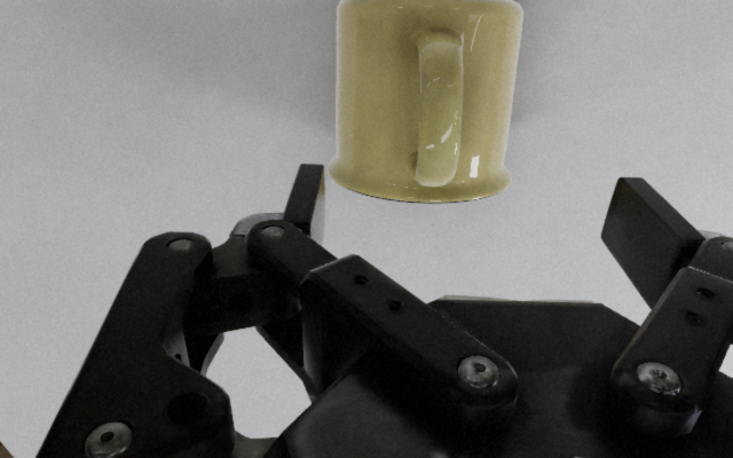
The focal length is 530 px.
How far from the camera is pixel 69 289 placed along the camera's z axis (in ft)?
1.261

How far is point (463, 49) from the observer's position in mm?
216

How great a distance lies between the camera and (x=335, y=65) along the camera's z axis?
304mm

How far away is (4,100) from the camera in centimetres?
32.2

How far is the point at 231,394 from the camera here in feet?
1.393

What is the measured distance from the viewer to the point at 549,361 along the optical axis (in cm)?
8.5

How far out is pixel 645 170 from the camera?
32.4 centimetres

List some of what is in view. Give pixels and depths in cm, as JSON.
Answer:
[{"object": "cup", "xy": [441, 102], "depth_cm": 19.0}]

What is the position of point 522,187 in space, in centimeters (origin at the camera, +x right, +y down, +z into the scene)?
(9.9, -2.6, 33.3)

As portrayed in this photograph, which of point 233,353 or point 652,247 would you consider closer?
point 652,247

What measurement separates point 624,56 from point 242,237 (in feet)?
0.865

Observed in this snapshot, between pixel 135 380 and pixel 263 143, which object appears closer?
pixel 135 380

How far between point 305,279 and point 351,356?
0.067 feet

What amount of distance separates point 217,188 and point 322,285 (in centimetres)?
26.9

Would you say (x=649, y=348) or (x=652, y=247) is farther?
(x=652, y=247)

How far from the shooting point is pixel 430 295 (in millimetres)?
373

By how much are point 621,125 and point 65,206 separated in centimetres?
35.8

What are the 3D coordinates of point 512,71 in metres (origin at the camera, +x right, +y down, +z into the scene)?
(0.066, -0.071, 0.238)
